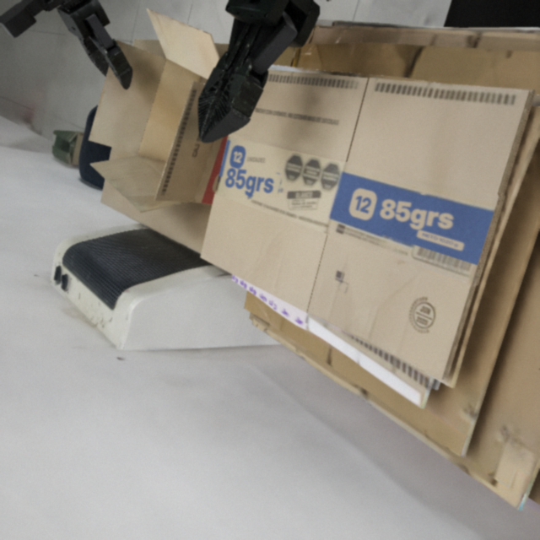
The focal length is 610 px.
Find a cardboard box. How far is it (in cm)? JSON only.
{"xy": [365, 170], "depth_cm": 67.5}
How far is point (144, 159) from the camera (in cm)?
120.3
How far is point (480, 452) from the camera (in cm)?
68.1
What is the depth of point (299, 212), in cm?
75.1
